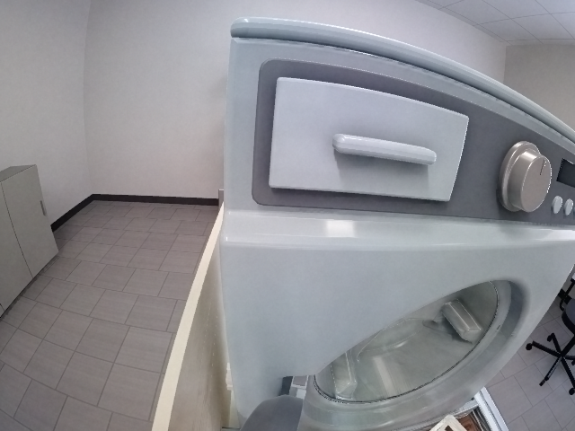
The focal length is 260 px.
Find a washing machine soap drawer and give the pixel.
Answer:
[421,136]

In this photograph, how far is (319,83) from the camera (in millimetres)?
99

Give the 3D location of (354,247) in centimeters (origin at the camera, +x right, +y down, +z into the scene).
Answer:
(3.2, 1.5, 12.3)

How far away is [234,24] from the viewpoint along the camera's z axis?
0.299 ft

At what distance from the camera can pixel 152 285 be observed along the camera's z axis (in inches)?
68.75

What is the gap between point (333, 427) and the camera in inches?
9.64

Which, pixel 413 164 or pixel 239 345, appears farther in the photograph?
pixel 239 345

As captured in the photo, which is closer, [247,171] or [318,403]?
[247,171]

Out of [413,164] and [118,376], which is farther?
[118,376]

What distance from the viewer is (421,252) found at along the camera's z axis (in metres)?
0.13

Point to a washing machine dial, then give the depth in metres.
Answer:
(526, 174), 0.108 metres

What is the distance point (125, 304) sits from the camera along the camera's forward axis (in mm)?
1519

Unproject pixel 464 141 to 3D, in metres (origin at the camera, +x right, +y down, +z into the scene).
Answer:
(0.098, -0.041, 0.117)

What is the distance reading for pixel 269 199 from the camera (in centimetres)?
12.4

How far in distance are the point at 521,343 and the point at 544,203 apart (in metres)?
0.22

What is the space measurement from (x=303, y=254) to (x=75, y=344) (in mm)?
1830

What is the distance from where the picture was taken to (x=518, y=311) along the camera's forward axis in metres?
0.19

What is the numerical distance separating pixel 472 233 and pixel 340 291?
0.09 meters

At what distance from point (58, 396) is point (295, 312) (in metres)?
1.66
